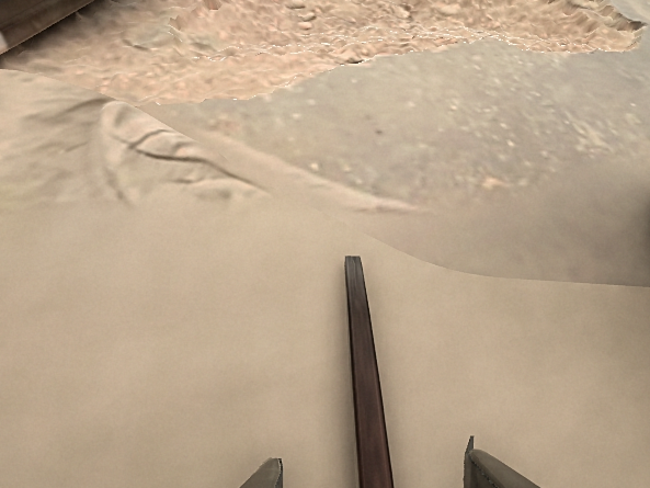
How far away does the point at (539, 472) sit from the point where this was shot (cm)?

Somewhere near 11.2 centimeters.

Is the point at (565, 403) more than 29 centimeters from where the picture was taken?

No

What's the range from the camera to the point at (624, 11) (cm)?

Its depth is about 26.5 centimeters.

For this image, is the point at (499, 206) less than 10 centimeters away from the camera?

No

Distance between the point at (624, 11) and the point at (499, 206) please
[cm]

That's roughly 21.5 centimeters.

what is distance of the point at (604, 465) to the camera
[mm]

The camera is 114 millimeters from the point at (604, 465).

